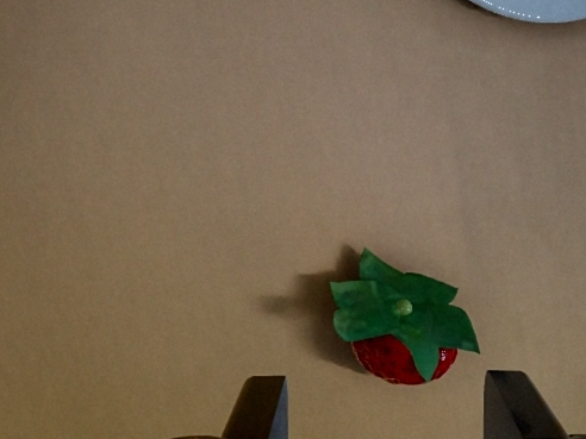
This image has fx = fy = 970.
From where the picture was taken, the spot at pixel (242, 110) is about 27.8 cm away.
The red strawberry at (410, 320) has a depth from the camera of 29.2 cm.
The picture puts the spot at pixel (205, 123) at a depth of 27.4 cm.
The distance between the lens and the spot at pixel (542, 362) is 35.8 cm.
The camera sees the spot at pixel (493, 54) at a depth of 31.3 cm.
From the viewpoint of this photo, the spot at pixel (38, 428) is 27.6 cm away.
